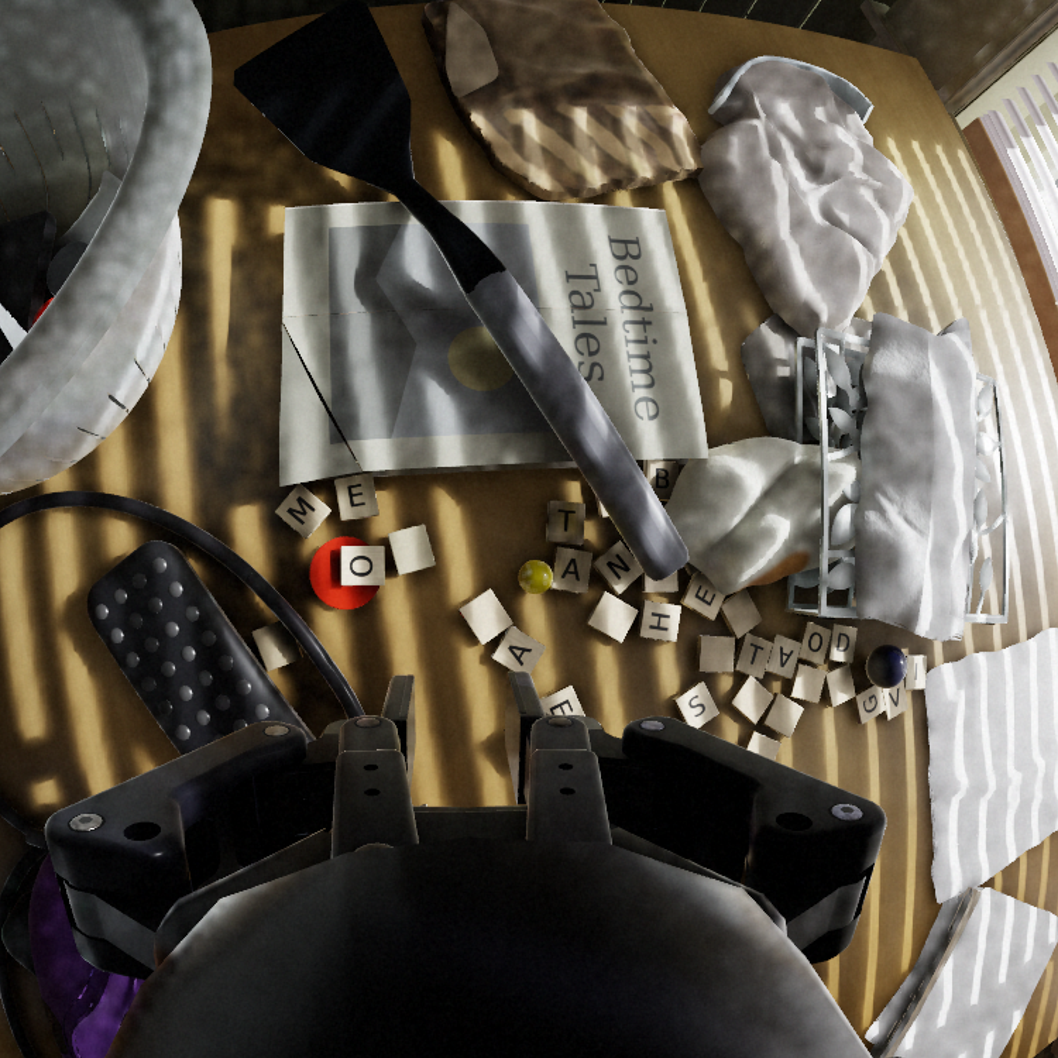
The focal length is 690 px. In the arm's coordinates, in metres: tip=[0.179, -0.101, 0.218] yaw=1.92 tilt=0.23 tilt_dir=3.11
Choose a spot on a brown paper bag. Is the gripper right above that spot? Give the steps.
Brown paper bag: at (581, 90)
Spot straight below the gripper: (430, 668)
Offset right in the image ≈ 0.088 m
Offset up in the image ≈ 0.334 m
Image right, in the arm's axes = (cos(yaw), sin(yaw)) = (cos(1.92), sin(1.92)) = (-0.342, 0.940)
Image up, in the arm's axes = (-sin(yaw), cos(yaw)) = (-0.940, -0.342)
Move = offset right × image right + offset up × image up = 0.088 × (-0.342, 0.940) + 0.334 × (-0.940, -0.342) = (-0.344, -0.032) m
Target = tip + move = (0.179, -0.101) + (-0.344, -0.032) = (-0.165, -0.133) m
Length of the move = √((-0.344)² + (-0.032)²) = 0.345 m
Lined up (within 0.02 m)? 0.345 ≥ 0.02, so no
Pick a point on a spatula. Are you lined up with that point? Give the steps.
Spatula: at (349, 71)
Spot straight below the gripper: (430, 668)
Offset right in the image ≈ -0.047 m
Offset up in the image ≈ 0.294 m
Image right, in the arm's axes = (cos(yaw), sin(yaw)) = (cos(1.92), sin(1.92)) = (-0.342, 0.940)
Image up, in the arm's axes = (-sin(yaw), cos(yaw)) = (-0.940, -0.342)
Move = offset right × image right + offset up × image up = -0.047 × (-0.342, 0.940) + 0.294 × (-0.940, -0.342) = (-0.260, -0.145) m
Target = tip + move = (0.179, -0.101) + (-0.260, -0.145) = (-0.081, -0.246) m
Length of the move = √((-0.260)² + (-0.145)²) = 0.298 m
Lined up (within 0.02 m)? 0.298 ≥ 0.02, so no
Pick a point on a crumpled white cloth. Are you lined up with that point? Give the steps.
Crumpled white cloth: at (776, 167)
Spot straight below the gripper: (430, 668)
Offset right in the image ≈ 0.205 m
Offset up in the image ≈ 0.288 m
Image right, in the arm's axes = (cos(yaw), sin(yaw)) = (cos(1.92), sin(1.92)) = (-0.342, 0.940)
Image up, in the arm's axes = (-sin(yaw), cos(yaw)) = (-0.940, -0.342)
Move = offset right × image right + offset up × image up = 0.205 × (-0.342, 0.940) + 0.288 × (-0.940, -0.342) = (-0.341, 0.094) m
Target = tip + move = (0.179, -0.101) + (-0.341, 0.094) = (-0.162, -0.007) m
Length of the move = √((-0.341)² + 0.094²) = 0.354 m
Lined up (within 0.02 m)? 0.354 ≥ 0.02, so no
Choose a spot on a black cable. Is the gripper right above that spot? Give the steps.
Black cable: at (30, 505)
Spot straight below the gripper: (430, 668)
Offset right in the image ≈ -0.201 m
Offset up in the image ≈ 0.075 m
Image right, in the arm's axes = (cos(yaw), sin(yaw)) = (cos(1.92), sin(1.92)) = (-0.342, 0.940)
Image up, in the arm's axes = (-sin(yaw), cos(yaw)) = (-0.940, -0.342)
Move = offset right × image right + offset up × image up = -0.201 × (-0.342, 0.940) + 0.075 × (-0.940, -0.342) = (-0.002, -0.215) m
Target = tip + move = (0.179, -0.101) + (-0.002, -0.215) = (0.177, -0.316) m
Length of the move = √((-0.002)² + (-0.215)²) = 0.215 m
Lined up (within 0.02 m)? 0.215 ≥ 0.02, so no
